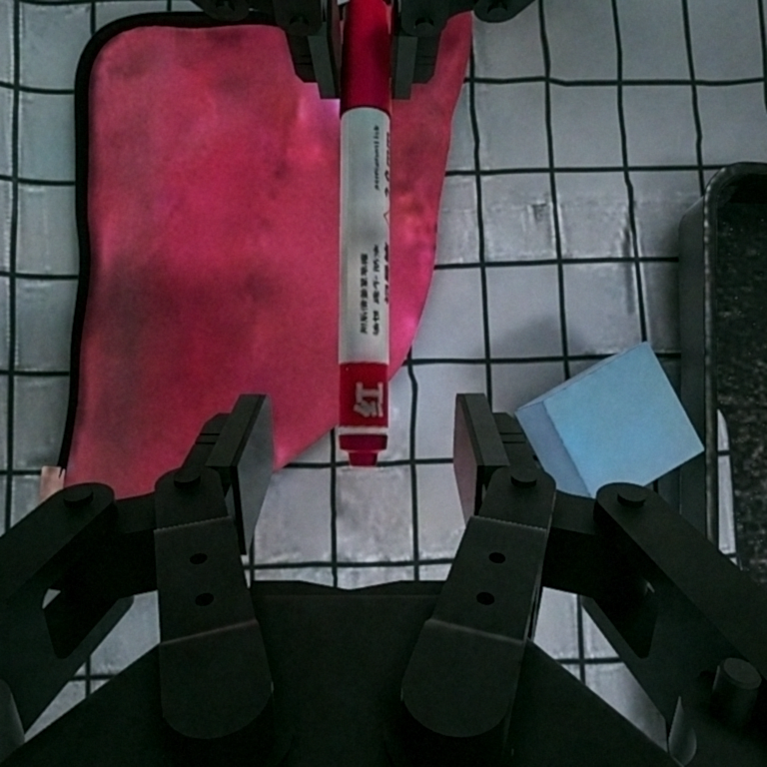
How far is the light blue cube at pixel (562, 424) displaced sideways from the gripper fingers?
A) 0.079 meters left B) 0.079 meters right
B)
How far is pixel (747, 497) displaced sideways from the gripper fingers?
A) 0.178 meters right B) 0.178 meters left
A)
How far is pixel (612, 471) displaced sideways from the gripper fingers?
A) 0.099 meters left B) 0.099 meters right
B)
How far is pixel (172, 26) displaced sideways from the gripper fingers?
A) 0.100 meters left B) 0.100 meters right
A)
What forward distance along the gripper's pointing direction separates the fingertips from the light blue cube?
A) 0.098 meters B) 0.182 meters C) 0.053 meters
A)
Looking at this wrist-camera photo, should the end effector go up or down to be pointed right at pixel (747, 497)?
A) down B) up
A)
What is the projected distance from the fingertips to pixel (172, 26) along the approach direction?
A) 0.235 meters B) 0.121 meters
A)
Tool tip moves 0.04 meters along its heading. Still short of pixel (612, 471) afterwards?
A) No B) Yes
B)
